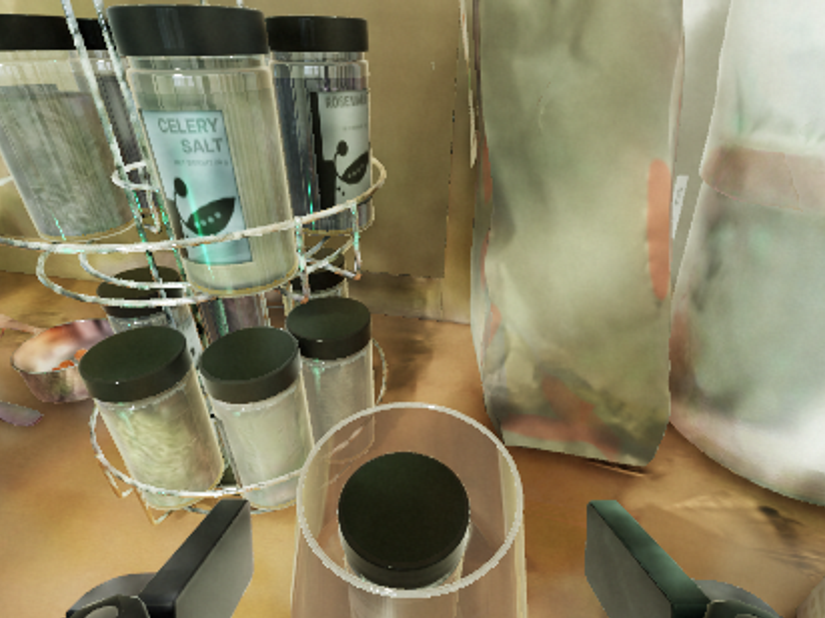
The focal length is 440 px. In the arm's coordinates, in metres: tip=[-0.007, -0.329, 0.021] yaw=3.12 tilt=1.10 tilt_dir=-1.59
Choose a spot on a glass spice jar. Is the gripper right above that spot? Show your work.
Glass spice jar: pixel (235, 185)
Going straight down, the gripper lands at: (416, 546)
Gap right in the picture ≈ -0.059 m
Gap up in the picture ≈ 0.069 m
Picture right, in the arm's axes = (cos(yaw), sin(yaw)) = (cos(3.12), sin(3.12)) = (-1.000, 0.022)
Picture up, in the arm's axes = (-sin(yaw), cos(yaw)) = (-0.022, -1.000)
Move = gap right · picture right + gap up · picture up = -0.059 · (-1.000, 0.022) + 0.069 · (-0.022, -1.000) = (0.057, -0.070) m
New position = tip + move = (-0.007, -0.329) + (0.057, -0.070) = (0.050, -0.399) m
Length of the move = √(0.057² + (-0.070)²) = 0.090 m
Lined up (within 0.02 m)? 0.090 ≥ 0.02, so no
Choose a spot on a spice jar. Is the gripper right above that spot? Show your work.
Spice jar: pixel (147, 403)
Going straight down, the gripper lands at: (416, 546)
Gap right in the picture ≈ -0.120 m
Gap up in the picture ≈ 0.069 m
Picture right, in the arm's axes = (cos(yaw), sin(yaw)) = (cos(3.12), sin(3.12)) = (-1.000, 0.022)
Picture up, in the arm's axes = (-sin(yaw), cos(yaw)) = (-0.022, -1.000)
Move = gap right · picture right + gap up · picture up = -0.120 · (-1.000, 0.022) + 0.069 · (-0.022, -1.000) = (0.118, -0.072) m
New position = tip + move = (-0.007, -0.329) + (0.118, -0.072) = (0.111, -0.401) m
Length of the move = √(0.118² + (-0.072)²) = 0.138 m
Lined up (within 0.02 m)? 0.138 ≥ 0.02, so no
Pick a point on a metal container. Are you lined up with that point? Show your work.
Metal container: pixel (43, 347)
Going straight down, the gripper lands at: (416, 546)
Gap right in the picture ≈ -0.290 m
Gap up in the picture ≈ 0.205 m
Picture right, in the arm's axes = (cos(yaw), sin(yaw)) = (cos(3.12), sin(3.12)) = (-1.000, 0.022)
Picture up, in the arm's axes = (-sin(yaw), cos(yaw)) = (-0.022, -1.000)
Move = gap right · picture right + gap up · picture up = -0.290 · (-1.000, 0.022) + 0.205 · (-0.022, -1.000) = (0.285, -0.211) m
New position = tip + move = (-0.007, -0.329) + (0.285, -0.211) = (0.278, -0.540) m
Length of the move = √(0.285² + (-0.211)²) = 0.355 m
Lined up (within 0.02 m)? 0.355 ≥ 0.02, so no
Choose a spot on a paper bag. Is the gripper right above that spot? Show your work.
Paper bag: pixel (545, 75)
Going straight down, the gripper lands at: (416, 546)
Gap right in the picture ≈ 0.057 m
Gap up in the picture ≈ 0.141 m
Picture right, in the arm's axes = (cos(yaw), sin(yaw)) = (cos(3.12), sin(3.12)) = (-1.000, 0.022)
Picture up, in the arm's axes = (-sin(yaw), cos(yaw)) = (-0.022, -1.000)
Move = gap right · picture right + gap up · picture up = 0.057 · (-1.000, 0.022) + 0.141 · (-0.022, -1.000) = (-0.060, -0.140) m
New position = tip + move = (-0.007, -0.329) + (-0.060, -0.140) = (-0.067, -0.469) m
Length of the move = √((-0.060)² + (-0.140)²) = 0.152 m
Lined up (within 0.02 m)? 0.152 ≥ 0.02, so no
